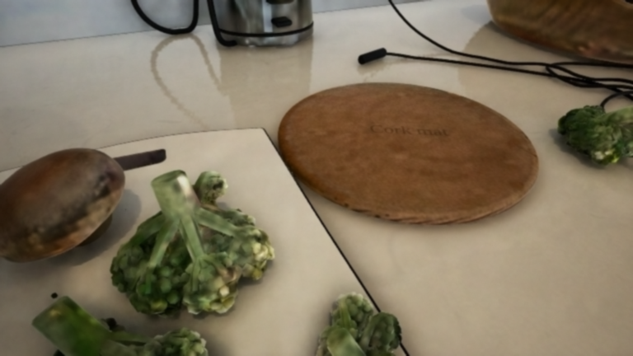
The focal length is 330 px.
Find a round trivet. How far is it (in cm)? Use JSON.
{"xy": [414, 180], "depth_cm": 19.9}
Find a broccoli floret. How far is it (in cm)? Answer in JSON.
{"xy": [597, 132], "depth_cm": 22.0}
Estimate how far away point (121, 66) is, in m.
0.366
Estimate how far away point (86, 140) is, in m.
0.244
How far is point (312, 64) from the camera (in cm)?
37.7
